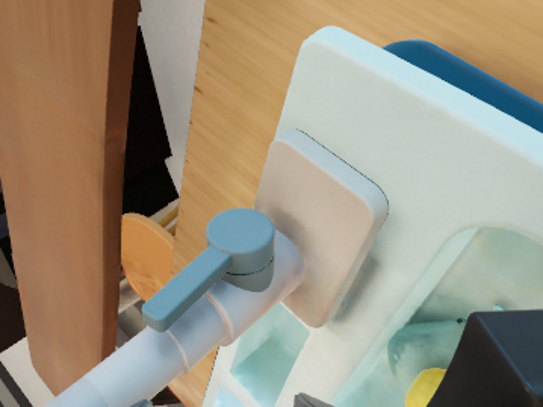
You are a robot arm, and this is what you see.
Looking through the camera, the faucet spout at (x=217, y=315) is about 197mm away.
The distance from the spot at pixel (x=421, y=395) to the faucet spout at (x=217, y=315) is 111mm.
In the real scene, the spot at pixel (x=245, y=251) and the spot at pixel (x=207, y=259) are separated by 13mm, point to point.
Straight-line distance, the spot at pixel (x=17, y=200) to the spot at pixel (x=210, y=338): 303mm.
